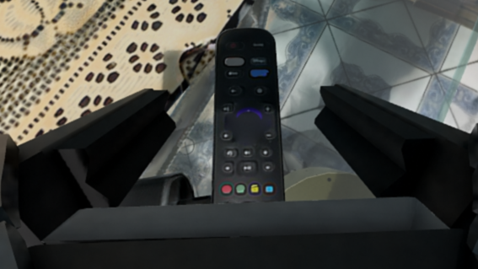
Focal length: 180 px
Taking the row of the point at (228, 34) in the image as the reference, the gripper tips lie below it.
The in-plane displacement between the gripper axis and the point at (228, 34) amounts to 12 mm left and 36 mm up.
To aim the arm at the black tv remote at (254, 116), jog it 7 mm right and 18 mm down.
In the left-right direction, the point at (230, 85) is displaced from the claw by 10 mm left.
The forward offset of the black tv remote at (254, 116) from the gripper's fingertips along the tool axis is 13 mm.
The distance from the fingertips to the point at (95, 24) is 155 mm.
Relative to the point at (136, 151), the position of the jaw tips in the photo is higher.
